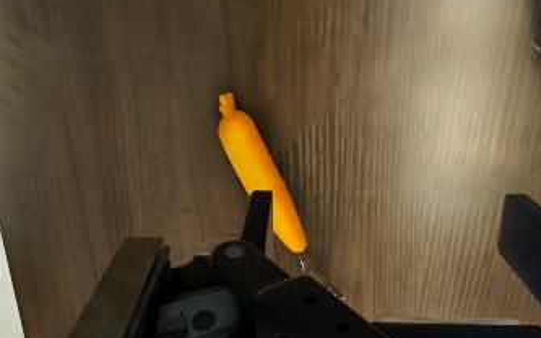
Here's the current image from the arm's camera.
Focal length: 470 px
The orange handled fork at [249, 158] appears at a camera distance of 246 millimeters.
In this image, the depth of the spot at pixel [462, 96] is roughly 244 millimeters.
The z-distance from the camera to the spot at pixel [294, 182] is 272 millimeters.
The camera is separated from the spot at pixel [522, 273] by 145 millimeters.
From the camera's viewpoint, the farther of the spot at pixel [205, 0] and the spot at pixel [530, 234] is the spot at pixel [205, 0].
